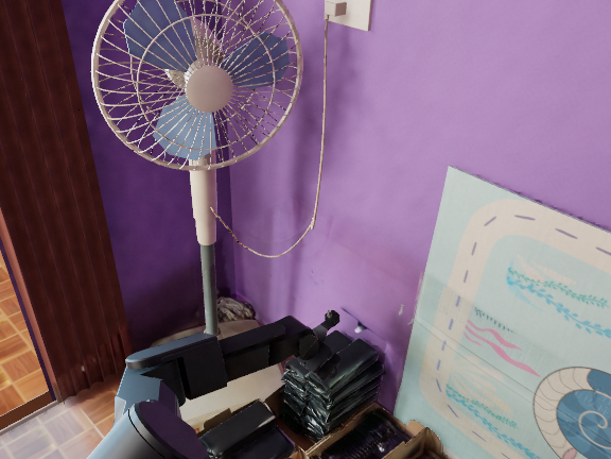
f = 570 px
**Question:** how about the spot at <504, 373>, is it farther than 600mm from the camera
Answer yes or no.
**Answer:** yes

**Question:** Does the spot at <604, 390> appear deeper in the image than the spot at <175, 443>? Answer yes or no.
**Answer:** yes

**Question:** Need to know the nearer one: the spot at <589, 305> or the spot at <219, 406>. Reply in plain English.
**Answer:** the spot at <589, 305>

**Question:** Depth to the spot at <79, 347>, please. (Unit: millimetres) Reply in plain English.
**Answer:** Close to 1504mm.

**Question:** How far is the spot at <561, 249> from where the picture was taken in millimetres? Reply in plain English.
**Answer:** Around 971mm.

**Question:** how far away is the spot at <604, 390> from the spot at <175, 443>
(Unit: millimetres) Reply in plain English.
**Answer:** Estimated: 762mm.

